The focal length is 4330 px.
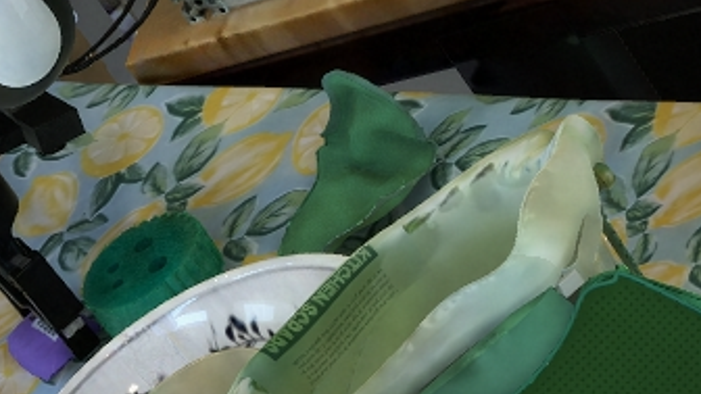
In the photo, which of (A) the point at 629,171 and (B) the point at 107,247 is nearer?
(A) the point at 629,171

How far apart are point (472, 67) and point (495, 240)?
0.664 meters

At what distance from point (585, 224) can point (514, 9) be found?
30.29 inches

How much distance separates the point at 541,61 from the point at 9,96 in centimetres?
51.9

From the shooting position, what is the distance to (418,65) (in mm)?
3387

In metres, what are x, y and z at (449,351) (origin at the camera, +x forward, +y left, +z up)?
(2.535, -0.058, -0.090)

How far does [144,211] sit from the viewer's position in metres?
3.285

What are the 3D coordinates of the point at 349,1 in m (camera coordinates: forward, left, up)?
(3.338, 0.001, 0.151)

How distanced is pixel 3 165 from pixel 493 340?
3.248 feet

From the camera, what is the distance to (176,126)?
3.349 m

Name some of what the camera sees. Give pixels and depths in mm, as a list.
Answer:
- green cloth (391, 163): 3143 mm

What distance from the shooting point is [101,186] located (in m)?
3.344

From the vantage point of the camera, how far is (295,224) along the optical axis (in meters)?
3.151

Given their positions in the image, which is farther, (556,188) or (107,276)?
(107,276)

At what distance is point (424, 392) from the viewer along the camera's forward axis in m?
2.528

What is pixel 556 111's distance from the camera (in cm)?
309.1

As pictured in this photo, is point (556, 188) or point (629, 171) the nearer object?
point (556, 188)

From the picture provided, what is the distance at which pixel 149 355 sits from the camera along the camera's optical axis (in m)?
3.044
